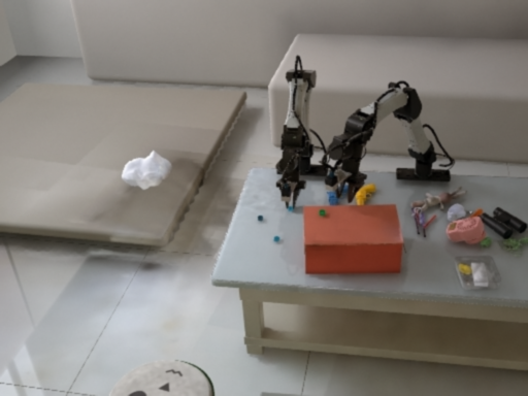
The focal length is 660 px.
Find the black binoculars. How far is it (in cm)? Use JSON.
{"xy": [500, 217], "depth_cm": 222.0}
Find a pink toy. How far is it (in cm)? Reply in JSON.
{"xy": [469, 227], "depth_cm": 211.1}
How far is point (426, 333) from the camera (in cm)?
227.7
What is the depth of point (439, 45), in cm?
369.6
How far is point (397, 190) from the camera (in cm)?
245.5
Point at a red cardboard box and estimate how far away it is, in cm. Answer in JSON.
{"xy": [377, 248], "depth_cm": 201.0}
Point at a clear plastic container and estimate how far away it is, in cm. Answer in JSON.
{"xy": [466, 286], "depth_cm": 196.8}
